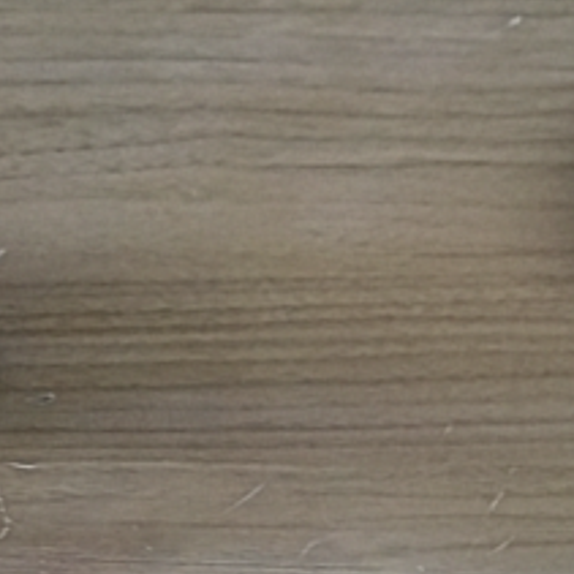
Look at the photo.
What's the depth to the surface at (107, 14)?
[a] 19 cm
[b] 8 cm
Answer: a
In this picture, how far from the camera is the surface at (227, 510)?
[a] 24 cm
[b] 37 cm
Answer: a
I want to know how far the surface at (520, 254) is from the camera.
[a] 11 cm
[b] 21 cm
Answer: b
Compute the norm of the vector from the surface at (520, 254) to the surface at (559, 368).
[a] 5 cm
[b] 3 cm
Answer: b
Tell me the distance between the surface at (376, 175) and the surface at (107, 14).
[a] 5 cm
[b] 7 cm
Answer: b
